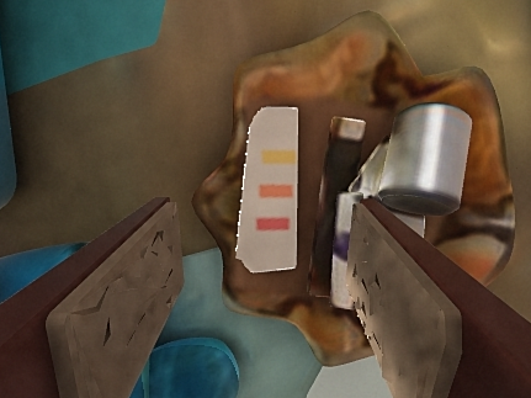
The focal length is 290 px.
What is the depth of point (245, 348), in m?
0.167
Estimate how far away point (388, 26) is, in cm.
12.7
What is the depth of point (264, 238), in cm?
13.7
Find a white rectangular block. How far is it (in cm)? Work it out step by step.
Position in the image: (277, 196)
Opposite edges: (265, 270), (268, 107)
Size in the image = √((268 - 265)² + (270 - 107)²) = 163 px
Real size ≈ 7.6 cm
Depth = focal length · real size / size in the image = 290 · 7.6 / 163 = 13.5 cm
